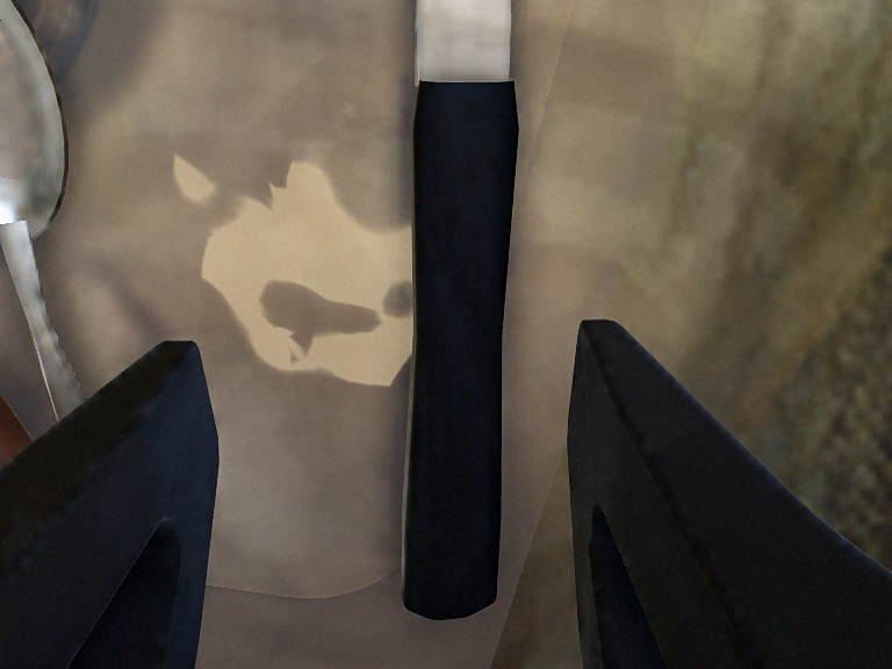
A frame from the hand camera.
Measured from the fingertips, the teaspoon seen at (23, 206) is 8.9 cm away.
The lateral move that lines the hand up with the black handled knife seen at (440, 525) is 0.4 cm right.
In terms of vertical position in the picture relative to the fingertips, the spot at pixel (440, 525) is further down.
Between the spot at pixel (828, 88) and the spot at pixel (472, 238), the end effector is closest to the spot at pixel (472, 238).
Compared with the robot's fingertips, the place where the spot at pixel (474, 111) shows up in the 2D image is higher.
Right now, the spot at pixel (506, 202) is 6.9 cm from the gripper tips.
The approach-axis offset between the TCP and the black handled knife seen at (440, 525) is 4.3 cm.
